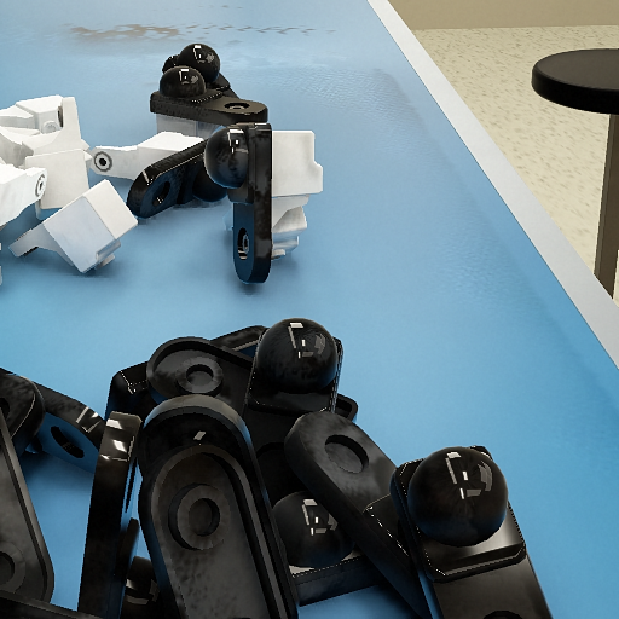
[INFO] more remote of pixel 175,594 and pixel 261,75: pixel 261,75
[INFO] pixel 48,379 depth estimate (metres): 0.37
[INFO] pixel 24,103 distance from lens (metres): 0.58
